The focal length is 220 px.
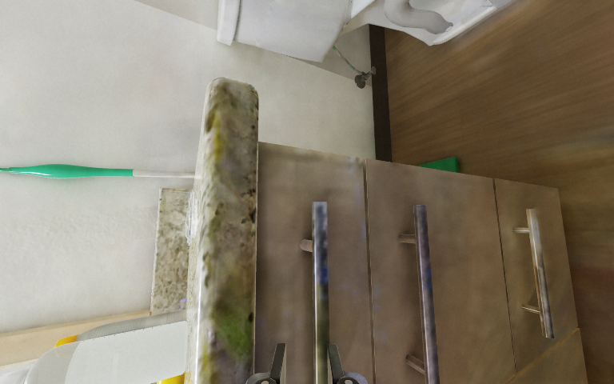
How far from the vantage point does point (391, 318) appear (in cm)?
22.9

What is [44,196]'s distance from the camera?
0.50 m

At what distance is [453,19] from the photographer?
77.7cm

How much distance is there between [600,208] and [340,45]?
0.99m

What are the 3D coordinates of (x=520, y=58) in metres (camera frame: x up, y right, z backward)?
(0.390, 0.627, -0.646)

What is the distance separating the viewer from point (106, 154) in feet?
1.83

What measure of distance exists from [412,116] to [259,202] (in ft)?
3.23

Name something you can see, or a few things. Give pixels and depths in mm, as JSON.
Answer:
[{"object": "toilet tank lid", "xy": [224, 7], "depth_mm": 578}, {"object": "drawer", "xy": [526, 242], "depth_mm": 400}, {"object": "mop", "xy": [37, 170], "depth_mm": 471}]

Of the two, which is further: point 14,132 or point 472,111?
point 472,111

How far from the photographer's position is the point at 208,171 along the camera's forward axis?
138mm

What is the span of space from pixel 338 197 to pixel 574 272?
72.5 centimetres

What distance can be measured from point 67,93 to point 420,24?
42.39 inches

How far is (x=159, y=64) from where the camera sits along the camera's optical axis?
63.8cm

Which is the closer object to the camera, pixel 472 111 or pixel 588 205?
pixel 588 205

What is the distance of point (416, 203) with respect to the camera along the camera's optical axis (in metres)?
0.27

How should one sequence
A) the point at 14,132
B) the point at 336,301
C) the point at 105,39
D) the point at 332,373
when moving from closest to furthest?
1. the point at 332,373
2. the point at 336,301
3. the point at 14,132
4. the point at 105,39

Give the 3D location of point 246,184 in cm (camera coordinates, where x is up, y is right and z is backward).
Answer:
(0.5, -3.9, -14.4)

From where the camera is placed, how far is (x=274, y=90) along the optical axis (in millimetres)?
804
